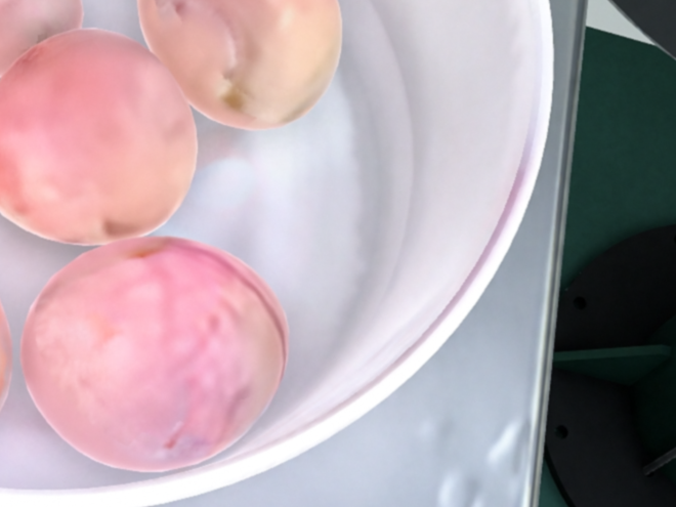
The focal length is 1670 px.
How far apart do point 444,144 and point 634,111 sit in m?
0.804

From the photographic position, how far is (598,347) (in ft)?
3.466

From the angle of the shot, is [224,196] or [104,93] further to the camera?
[224,196]

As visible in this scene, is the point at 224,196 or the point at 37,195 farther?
the point at 224,196

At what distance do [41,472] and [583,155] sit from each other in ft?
2.645

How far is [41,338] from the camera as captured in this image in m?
0.321

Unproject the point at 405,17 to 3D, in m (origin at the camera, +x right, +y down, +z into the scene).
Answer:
(0.015, -0.052, 0.371)

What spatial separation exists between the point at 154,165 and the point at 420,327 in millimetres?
74

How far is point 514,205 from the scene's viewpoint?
305 mm

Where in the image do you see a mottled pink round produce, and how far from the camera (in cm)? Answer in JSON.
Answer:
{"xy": [120, 391], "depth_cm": 31.6}

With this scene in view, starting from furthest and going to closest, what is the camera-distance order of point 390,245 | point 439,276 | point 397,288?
point 390,245 > point 397,288 > point 439,276

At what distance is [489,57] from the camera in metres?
0.337

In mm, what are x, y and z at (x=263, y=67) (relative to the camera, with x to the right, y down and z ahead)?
(-16, -39, 352)

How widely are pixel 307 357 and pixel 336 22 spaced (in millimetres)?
74

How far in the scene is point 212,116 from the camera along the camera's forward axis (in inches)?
14.37

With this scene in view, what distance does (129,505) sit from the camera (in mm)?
275

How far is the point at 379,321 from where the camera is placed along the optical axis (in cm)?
34.7

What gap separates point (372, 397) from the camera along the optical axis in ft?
0.942
